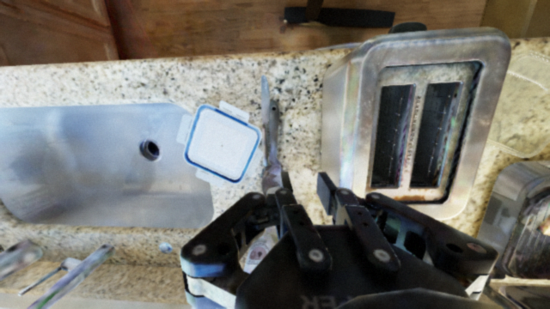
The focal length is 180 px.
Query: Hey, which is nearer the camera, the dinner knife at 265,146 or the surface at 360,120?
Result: Of the dinner knife at 265,146 and the surface at 360,120, the camera is closer to the surface at 360,120.
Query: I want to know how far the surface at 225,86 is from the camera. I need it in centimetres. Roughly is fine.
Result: The camera sees the surface at 225,86 at a depth of 43 centimetres.
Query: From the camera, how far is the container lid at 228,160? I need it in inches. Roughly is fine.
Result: Measured from the camera, the container lid at 228,160 is 19 inches away.
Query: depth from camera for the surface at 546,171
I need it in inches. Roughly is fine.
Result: From the viewpoint of this photo, the surface at 546,171 is 15 inches away.
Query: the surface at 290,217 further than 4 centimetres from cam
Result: Yes.
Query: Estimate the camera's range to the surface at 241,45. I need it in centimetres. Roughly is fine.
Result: In camera coordinates, the surface at 241,45 has a depth of 121 centimetres.
